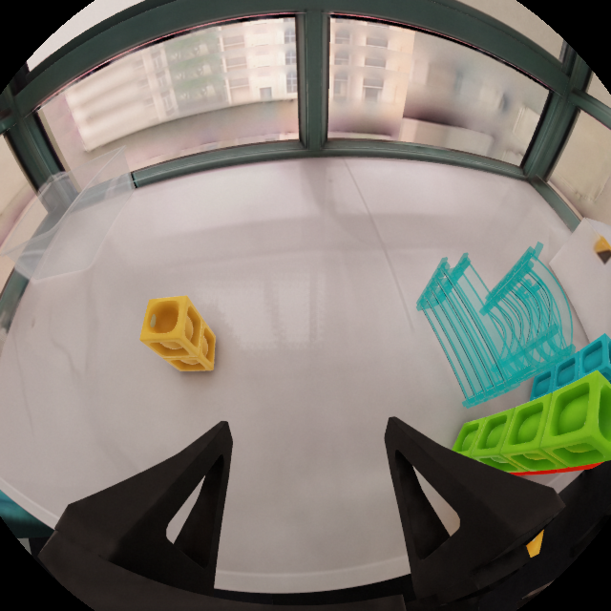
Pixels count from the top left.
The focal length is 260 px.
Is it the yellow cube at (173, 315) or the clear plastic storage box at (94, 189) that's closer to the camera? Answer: The yellow cube, by the look of it.
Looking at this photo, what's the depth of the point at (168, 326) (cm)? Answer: Depth: 21.3 centimetres.
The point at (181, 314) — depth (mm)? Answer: Its depth is about 204 millimetres.
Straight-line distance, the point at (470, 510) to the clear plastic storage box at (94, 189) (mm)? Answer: That's roughly 606 millimetres.
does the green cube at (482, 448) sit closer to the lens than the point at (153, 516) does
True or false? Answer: false
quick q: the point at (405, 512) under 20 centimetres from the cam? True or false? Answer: true
